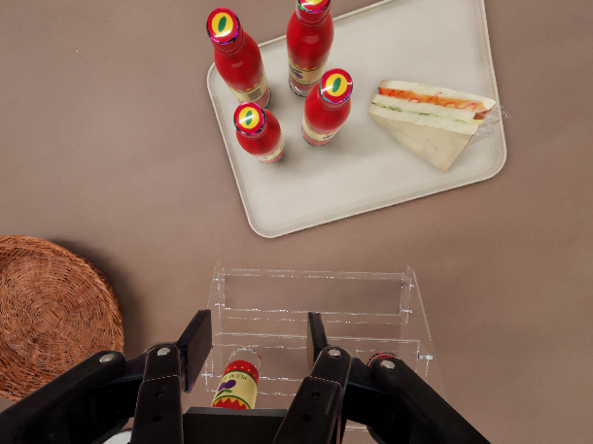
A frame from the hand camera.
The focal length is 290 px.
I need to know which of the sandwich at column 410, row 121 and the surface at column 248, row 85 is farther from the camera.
The sandwich at column 410, row 121.
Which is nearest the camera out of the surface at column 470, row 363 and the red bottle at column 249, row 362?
The red bottle at column 249, row 362.
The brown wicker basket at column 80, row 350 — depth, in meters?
0.458 meters.
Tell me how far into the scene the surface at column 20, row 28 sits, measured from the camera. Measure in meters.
0.413 meters.
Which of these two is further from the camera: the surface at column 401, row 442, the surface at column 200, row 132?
The surface at column 200, row 132.
